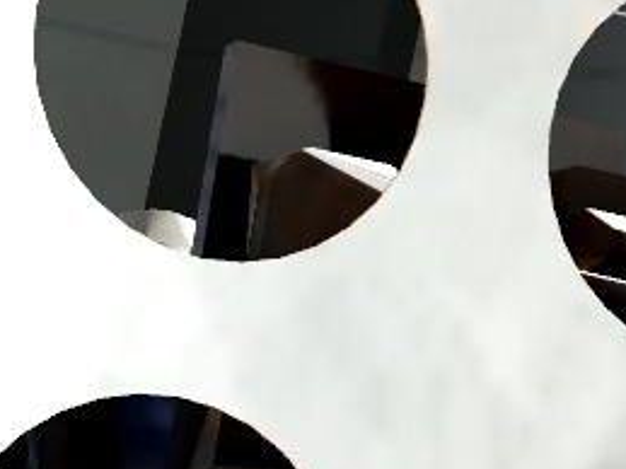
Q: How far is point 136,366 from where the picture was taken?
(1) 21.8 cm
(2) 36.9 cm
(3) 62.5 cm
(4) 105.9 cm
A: (1) 21.8 cm
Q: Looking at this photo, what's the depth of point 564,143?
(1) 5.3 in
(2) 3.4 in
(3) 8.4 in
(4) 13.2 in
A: (4) 13.2 in
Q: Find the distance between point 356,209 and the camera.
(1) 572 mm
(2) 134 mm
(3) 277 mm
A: (3) 277 mm
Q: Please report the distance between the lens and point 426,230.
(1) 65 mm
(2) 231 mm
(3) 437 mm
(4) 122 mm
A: (2) 231 mm
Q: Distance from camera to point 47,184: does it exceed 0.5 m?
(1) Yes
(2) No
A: (2) No
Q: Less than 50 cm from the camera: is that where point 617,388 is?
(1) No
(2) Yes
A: (2) Yes
